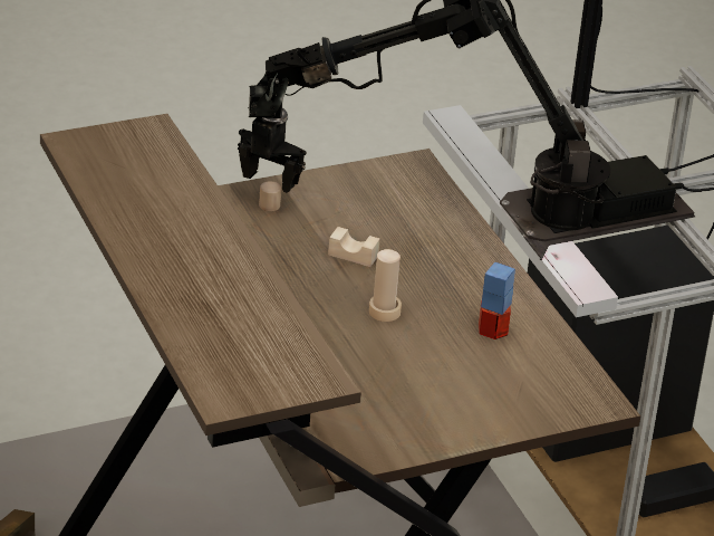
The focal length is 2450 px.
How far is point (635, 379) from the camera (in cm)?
377.0
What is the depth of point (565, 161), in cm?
329.9
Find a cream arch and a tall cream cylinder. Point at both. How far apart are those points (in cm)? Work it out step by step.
Cream arch: pixel (367, 248), depth ≈ 324.4 cm
Tall cream cylinder: pixel (384, 260), depth ≈ 311.8 cm
Offset in the image plane ≈ 2.7 cm
Depth offset = 324.4 - 311.8 = 12.6 cm
Straight-line distance = √(offset in the image plane² + depth offset²) = √(2.7² + 12.6²) = 12.9 cm
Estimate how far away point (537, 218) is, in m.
3.367
